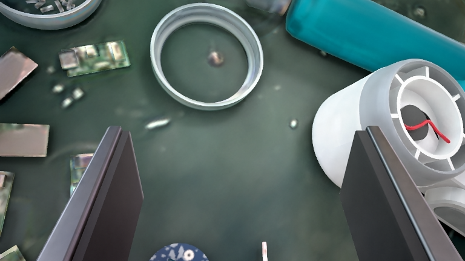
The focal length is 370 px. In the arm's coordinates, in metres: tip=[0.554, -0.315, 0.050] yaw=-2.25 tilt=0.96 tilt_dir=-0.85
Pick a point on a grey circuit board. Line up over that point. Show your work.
Grey circuit board: at (14, 135)
Going straight down, the gripper lands at: (205, 192)
Offset right in the picture: about -0.088 m
Offset up in the picture: about 0.024 m
Picture right, in the arm's axes = (cos(yaw), sin(yaw)) = (cos(-2.25), sin(-2.25)) = (-0.628, -0.778)
Picture up, in the arm's axes = (-sin(yaw), cos(yaw)) = (0.778, -0.628)
Move = offset right * picture right + offset up * picture up = -0.088 * (-0.628, -0.778) + 0.024 * (0.778, -0.628) = (0.074, 0.053) m
Goal = tip + move = (0.554, -0.315) + (0.074, 0.053) = (0.628, -0.262) m
Length of the move = sqrt(0.074^2 + 0.053^2) = 0.091 m
Lined up before moving (within 0.02 m)? 0.091 >= 0.02, so no
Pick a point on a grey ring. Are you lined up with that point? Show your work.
Grey ring: at (253, 42)
Going straight down, the gripper lands at: (205, 192)
Offset right in the picture: about 0.024 m
Offset up in the picture: about 0.083 m
Picture right, in the arm's axes = (cos(yaw), sin(yaw)) = (cos(-2.25), sin(-2.25)) = (-0.628, -0.778)
Picture up, in the arm's axes = (-sin(yaw), cos(yaw)) = (0.778, -0.628)
Move = offset right * picture right + offset up * picture up = 0.024 * (-0.628, -0.778) + 0.083 * (0.778, -0.628) = (0.050, -0.071) m
Goal = tip + move = (0.554, -0.315) + (0.050, -0.071) = (0.604, -0.386) m
Length of the move = sqrt(0.050^2 + (-0.071)^2) = 0.087 m
Lined up (within 0.02 m)? 0.087 >= 0.02, so no
